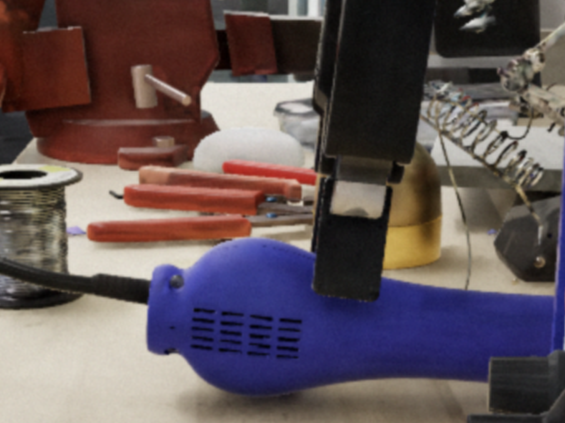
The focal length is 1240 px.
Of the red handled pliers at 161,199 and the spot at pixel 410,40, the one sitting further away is the red handled pliers at 161,199.
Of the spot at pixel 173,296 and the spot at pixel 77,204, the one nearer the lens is the spot at pixel 173,296.
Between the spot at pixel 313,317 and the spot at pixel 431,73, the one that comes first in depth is the spot at pixel 313,317.
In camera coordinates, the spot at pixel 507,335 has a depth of 42 cm.
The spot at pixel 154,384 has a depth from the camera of 46 cm.
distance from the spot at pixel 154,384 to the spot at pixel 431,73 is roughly 72 cm
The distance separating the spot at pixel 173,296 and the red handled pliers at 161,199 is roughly 32 cm.
